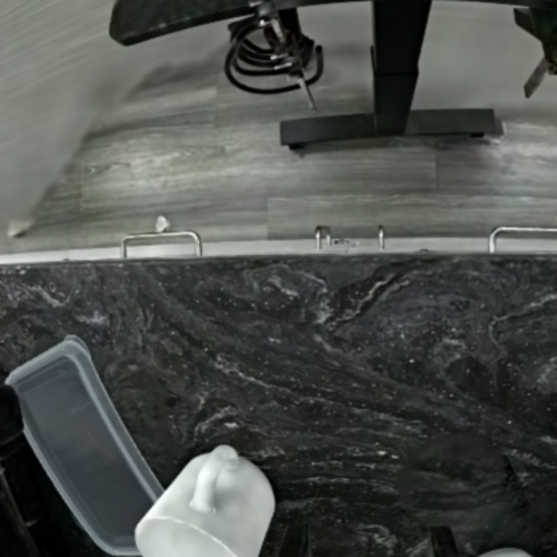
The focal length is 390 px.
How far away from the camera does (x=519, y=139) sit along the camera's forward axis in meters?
0.92

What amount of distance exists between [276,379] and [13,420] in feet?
0.94

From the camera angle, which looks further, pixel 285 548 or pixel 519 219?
pixel 519 219

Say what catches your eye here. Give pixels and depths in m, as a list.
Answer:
- white cup [231,496]: 0.224 m
- plastic food tub lid [66,419]: 0.318 m

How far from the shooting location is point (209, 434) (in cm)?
27.9

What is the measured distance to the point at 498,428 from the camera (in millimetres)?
223

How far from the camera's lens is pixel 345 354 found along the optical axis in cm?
24.3

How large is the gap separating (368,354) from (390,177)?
2.967ft

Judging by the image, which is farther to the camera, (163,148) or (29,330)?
(163,148)

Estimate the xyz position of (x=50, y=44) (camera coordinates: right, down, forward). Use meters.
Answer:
(-1.078, -0.996, 1.309)

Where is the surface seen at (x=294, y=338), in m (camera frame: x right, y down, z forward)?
(0.010, 0.039, 0.250)

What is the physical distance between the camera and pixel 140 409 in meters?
0.29

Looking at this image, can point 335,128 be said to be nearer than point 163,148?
Yes

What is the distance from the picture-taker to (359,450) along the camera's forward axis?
25.0 centimetres

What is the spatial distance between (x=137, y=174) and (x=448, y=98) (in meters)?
1.02

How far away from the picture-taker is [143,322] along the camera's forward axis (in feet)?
0.92

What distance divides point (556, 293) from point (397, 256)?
11.0 cm

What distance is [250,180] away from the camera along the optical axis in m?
1.14
